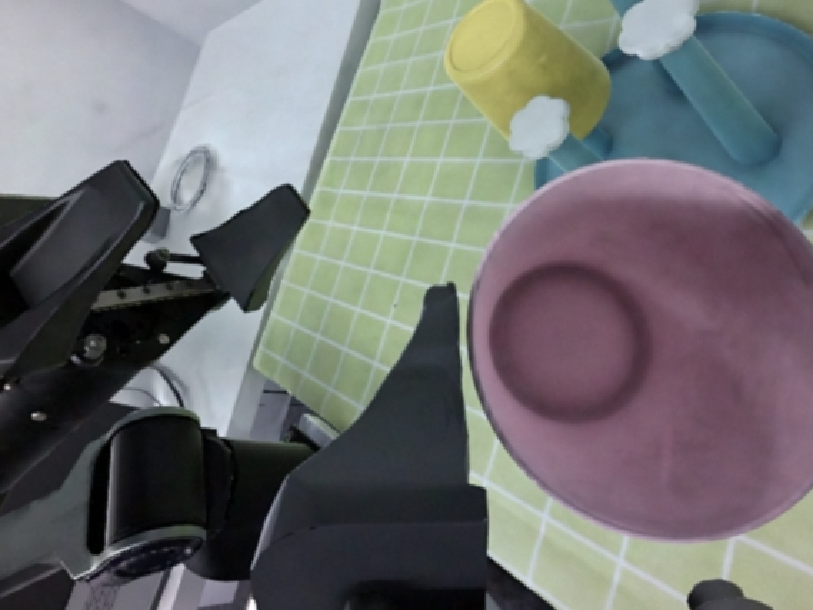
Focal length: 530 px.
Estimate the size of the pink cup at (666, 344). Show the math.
Physical span ~ 7.6 cm
Endpoints: (531, 480), (791, 220)
Span in pixels = sqrt((791 - 531)**2 + (480 - 220)**2) = 368 px
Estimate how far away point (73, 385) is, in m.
0.24
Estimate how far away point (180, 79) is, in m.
1.51
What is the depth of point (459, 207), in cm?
46.2
